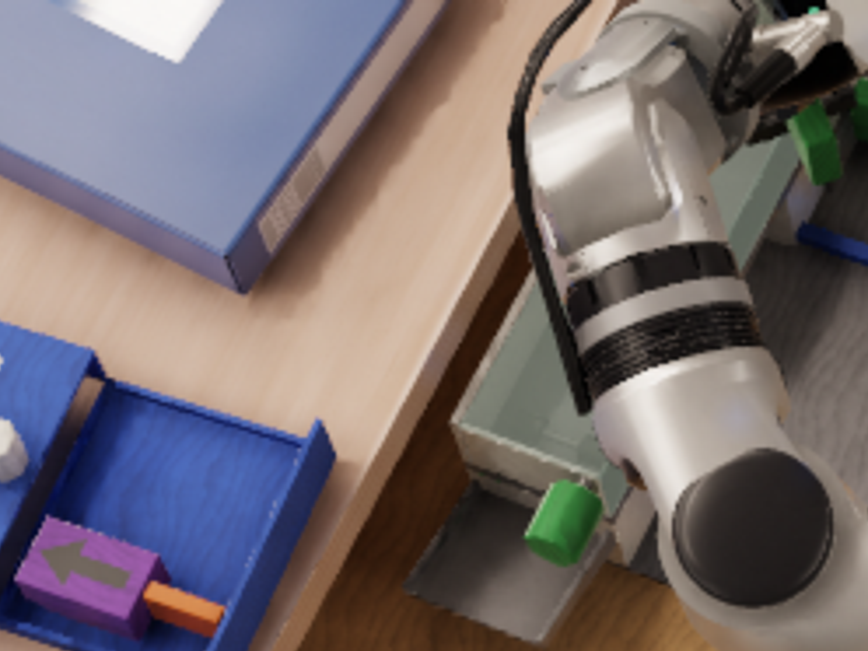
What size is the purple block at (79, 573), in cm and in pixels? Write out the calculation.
True size: about 5.0 cm
Edge pixels: (28, 555), (143, 596)
Size in the image = sqrt((143 - 28)^2 + (596 - 555)^2) = 122 px
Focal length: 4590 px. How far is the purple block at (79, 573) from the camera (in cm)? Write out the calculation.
Depth = focal length * true size / size in the image = 4590 * 5.0 / 122 = 188.1 cm
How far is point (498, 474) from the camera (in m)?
1.859
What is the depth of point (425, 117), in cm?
186.3
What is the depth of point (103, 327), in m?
1.845
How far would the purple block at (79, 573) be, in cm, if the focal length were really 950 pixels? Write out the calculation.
Depth = focal length * true size / size in the image = 950 * 5.0 / 122 = 38.9 cm
